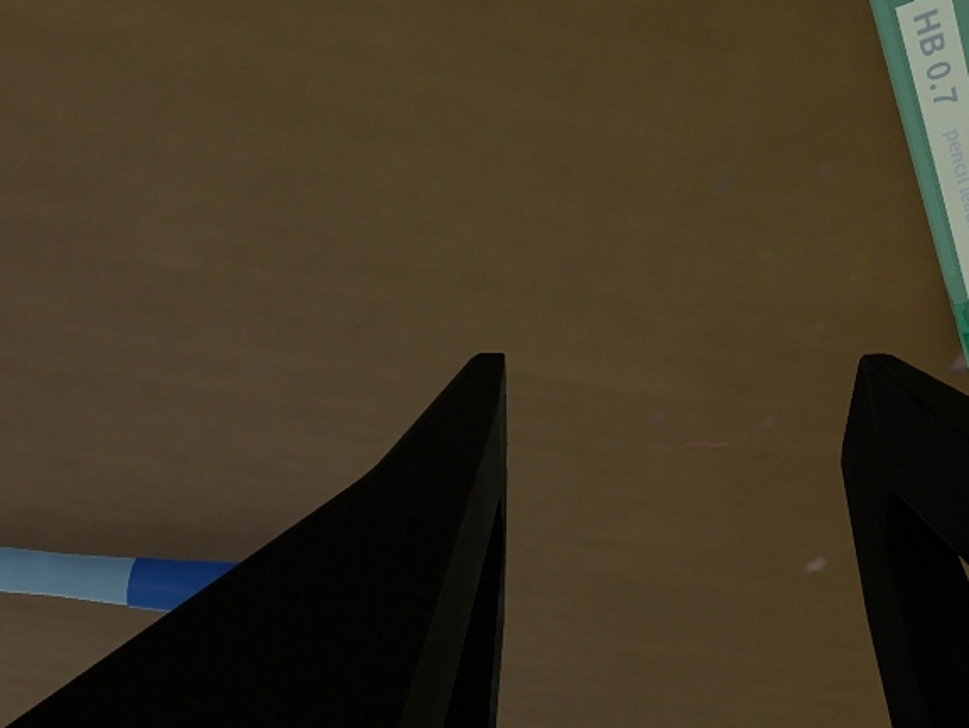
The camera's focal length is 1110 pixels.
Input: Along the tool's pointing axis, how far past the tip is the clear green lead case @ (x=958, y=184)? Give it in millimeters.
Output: about 46 mm
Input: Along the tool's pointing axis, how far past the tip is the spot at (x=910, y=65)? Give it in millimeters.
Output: about 44 mm
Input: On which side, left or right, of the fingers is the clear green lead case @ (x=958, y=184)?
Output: right
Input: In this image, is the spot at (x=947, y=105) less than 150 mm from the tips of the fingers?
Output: yes
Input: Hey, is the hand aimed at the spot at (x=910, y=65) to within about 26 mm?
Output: no
